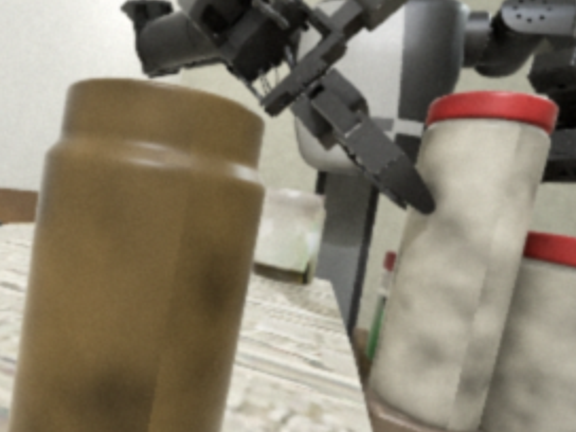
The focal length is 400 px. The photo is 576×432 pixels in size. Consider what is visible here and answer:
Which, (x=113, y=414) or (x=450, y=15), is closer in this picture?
(x=113, y=414)

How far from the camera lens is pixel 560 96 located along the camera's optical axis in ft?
2.056

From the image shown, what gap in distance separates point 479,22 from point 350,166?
1.102 ft

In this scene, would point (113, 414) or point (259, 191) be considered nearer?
point (113, 414)

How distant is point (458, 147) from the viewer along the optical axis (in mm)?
371

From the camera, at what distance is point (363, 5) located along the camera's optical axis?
0.404m

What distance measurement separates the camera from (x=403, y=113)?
0.807 metres

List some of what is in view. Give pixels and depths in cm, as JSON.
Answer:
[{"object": "jar", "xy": [494, 142], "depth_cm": 36.3}]

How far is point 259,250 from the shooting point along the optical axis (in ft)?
2.192

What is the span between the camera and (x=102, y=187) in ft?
0.350

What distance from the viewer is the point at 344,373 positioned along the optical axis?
12.90 inches

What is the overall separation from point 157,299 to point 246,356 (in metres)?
0.210

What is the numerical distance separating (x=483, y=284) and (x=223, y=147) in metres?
0.296

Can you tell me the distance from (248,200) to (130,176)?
0.041 meters

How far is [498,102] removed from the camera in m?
0.363

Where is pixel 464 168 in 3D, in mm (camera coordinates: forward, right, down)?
(367, 123, -40)

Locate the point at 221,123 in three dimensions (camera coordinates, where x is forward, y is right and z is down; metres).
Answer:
(0.124, -0.024, -0.030)
